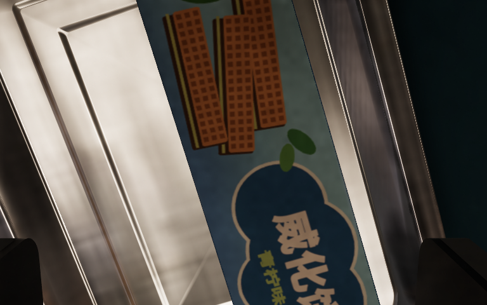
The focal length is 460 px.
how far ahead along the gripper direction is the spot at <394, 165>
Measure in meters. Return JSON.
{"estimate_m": 0.113}

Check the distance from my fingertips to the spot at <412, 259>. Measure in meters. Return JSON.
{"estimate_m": 0.148}

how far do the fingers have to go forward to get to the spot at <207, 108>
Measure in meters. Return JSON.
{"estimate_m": 0.082}

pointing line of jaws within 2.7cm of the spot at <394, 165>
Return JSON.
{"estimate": false}

